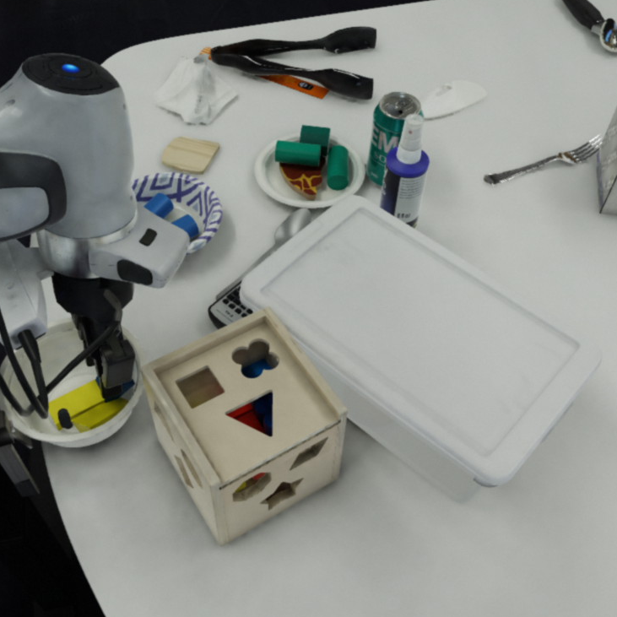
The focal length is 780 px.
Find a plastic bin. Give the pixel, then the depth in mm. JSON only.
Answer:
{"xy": [406, 440], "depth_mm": 768}

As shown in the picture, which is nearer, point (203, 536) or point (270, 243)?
point (203, 536)

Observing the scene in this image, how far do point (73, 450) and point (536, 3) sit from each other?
109.6 centimetres

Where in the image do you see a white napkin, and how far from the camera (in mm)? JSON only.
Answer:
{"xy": [197, 90], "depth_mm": 1156}

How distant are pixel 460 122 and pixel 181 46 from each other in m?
0.47

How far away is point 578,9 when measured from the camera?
132.4cm

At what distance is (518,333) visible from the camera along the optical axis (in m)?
0.78

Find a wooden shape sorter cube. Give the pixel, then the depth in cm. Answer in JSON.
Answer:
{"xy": [192, 414], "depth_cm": 70.1}

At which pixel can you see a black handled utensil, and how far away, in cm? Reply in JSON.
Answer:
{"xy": [610, 37], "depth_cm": 129.4}

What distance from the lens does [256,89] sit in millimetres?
1201

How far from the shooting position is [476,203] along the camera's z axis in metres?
1.06

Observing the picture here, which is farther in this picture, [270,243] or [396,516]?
[270,243]

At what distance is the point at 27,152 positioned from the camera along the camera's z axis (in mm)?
575

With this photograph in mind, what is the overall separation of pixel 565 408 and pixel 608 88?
705 mm

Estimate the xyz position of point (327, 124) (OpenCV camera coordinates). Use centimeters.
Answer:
(2.9, -27.4, 115.5)

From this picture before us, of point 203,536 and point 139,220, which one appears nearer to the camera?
point 139,220

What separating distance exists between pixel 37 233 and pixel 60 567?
0.84m

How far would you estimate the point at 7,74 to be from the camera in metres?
2.41

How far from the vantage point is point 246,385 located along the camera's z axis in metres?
0.72

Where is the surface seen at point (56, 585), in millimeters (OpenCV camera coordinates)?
(-416, 458, 1278)

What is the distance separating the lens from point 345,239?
0.85 meters
